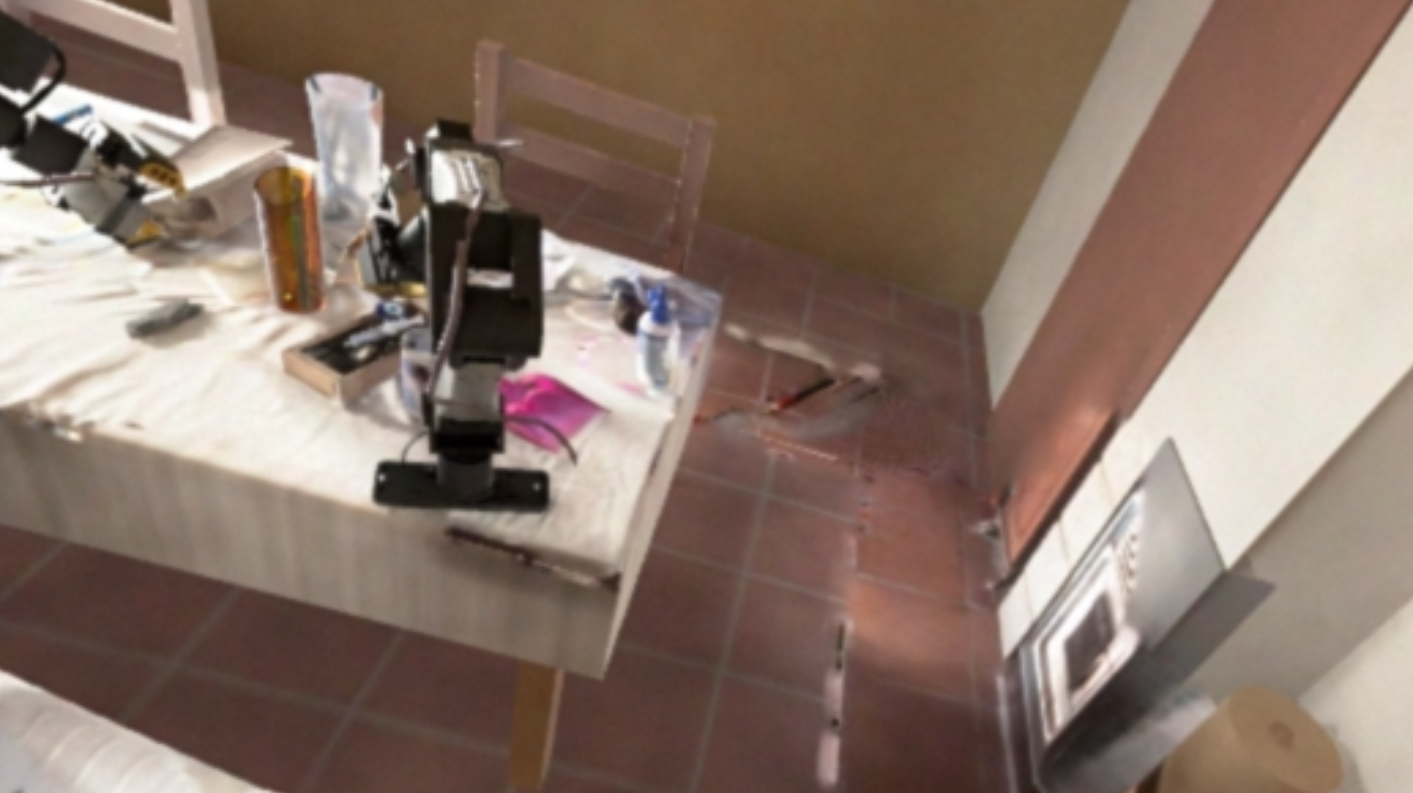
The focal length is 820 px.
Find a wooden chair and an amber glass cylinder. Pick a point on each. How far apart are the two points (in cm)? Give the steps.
Wooden chair: pixel (632, 110), depth ≈ 167.9 cm
Amber glass cylinder: pixel (299, 244), depth ≈ 111.7 cm
Offset across the image ≈ 56.3 cm
Depth offset = 167.9 - 111.7 = 56.2 cm
Total distance = sqrt(offset across the image^2 + depth offset^2) = sqrt(56.3^2 + 56.2^2) = 79.5 cm
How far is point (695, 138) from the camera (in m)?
1.69
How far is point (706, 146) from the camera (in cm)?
169.8
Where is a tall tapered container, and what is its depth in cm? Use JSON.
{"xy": [362, 108], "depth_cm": 129.0}
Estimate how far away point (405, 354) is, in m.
1.04
